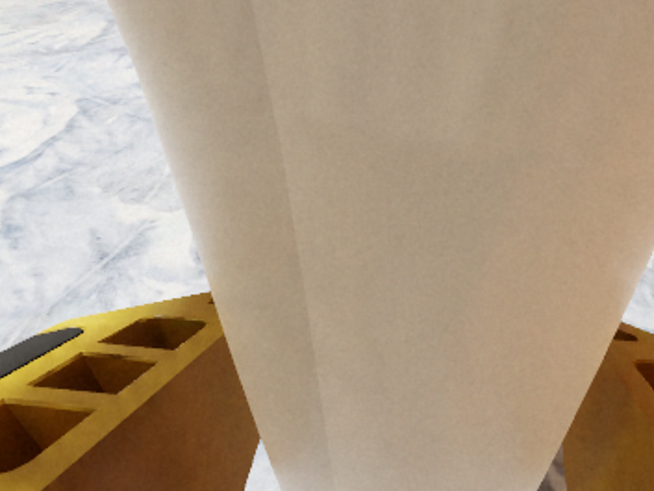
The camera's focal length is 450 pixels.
> What's the camera depth reading for point (x=165, y=193)? Reply in plain English.
Depth: 296 millimetres.
> What's the range from the camera to point (x=428, y=89)? Reply in plain English.
Its depth is about 21 millimetres.
> What's the camera depth reading for point (x=210, y=110)? Reply in plain English.
29 millimetres from the camera.
> Work out which of point (x=30, y=315) and point (x=521, y=67) is closer to the camera. Reply in plain English.
The nearer one is point (x=521, y=67).
> I'd like the distance from the camera to point (x=534, y=176). Reply in plain English.
24 millimetres.
> What's the camera depth reading for point (x=149, y=238)? Reply in plain English.
The depth is 267 millimetres.
> Not the pixel distance, the real one: how far is point (x=149, y=238) from point (x=165, y=193)? Reply in plain English.
roughly 40 millimetres
> How far apart, point to point, are point (x=521, y=67) and point (x=210, y=110)? Reply in plain English.
Approximately 18 millimetres.
